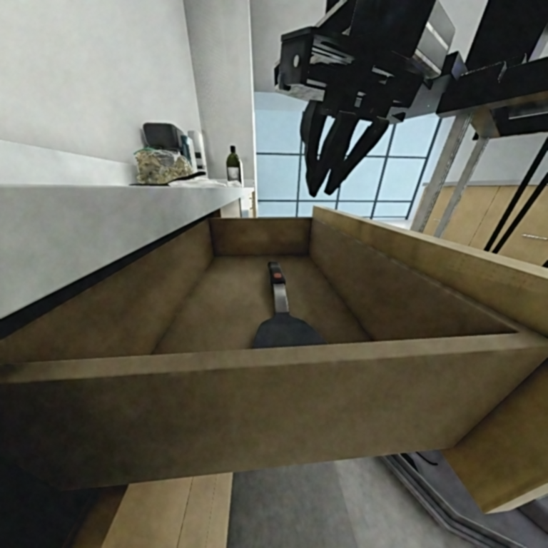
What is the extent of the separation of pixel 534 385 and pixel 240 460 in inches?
6.45

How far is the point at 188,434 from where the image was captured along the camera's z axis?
8.6 centimetres

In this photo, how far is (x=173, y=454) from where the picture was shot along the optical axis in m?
0.10

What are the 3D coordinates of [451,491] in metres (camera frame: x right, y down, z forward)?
(0.494, 0.605, 0.478)

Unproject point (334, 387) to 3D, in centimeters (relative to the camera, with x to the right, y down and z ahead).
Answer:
(2.7, 5.2, 7.8)

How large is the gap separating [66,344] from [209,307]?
0.499 ft

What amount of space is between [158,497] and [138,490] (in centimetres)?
4.3

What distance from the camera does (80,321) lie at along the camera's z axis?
11.2 cm

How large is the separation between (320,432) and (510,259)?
0.504 ft

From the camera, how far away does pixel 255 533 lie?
0.46 metres

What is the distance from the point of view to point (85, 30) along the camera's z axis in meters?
0.68

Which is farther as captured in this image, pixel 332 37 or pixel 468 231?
pixel 468 231

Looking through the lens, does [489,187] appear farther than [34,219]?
Yes

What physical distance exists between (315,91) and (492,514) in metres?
1.08

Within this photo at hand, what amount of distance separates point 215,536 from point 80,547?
15.31 inches

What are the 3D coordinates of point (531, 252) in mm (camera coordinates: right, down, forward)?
(1605, -135, 1069)

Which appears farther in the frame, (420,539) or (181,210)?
(420,539)

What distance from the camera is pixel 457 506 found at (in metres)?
0.46

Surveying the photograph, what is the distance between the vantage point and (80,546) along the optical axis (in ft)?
0.32

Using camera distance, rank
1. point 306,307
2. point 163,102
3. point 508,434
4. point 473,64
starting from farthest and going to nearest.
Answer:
point 163,102 → point 473,64 → point 306,307 → point 508,434

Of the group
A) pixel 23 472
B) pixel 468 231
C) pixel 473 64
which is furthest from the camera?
pixel 468 231

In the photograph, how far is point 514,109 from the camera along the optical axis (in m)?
0.44

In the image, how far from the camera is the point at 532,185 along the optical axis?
1071 millimetres
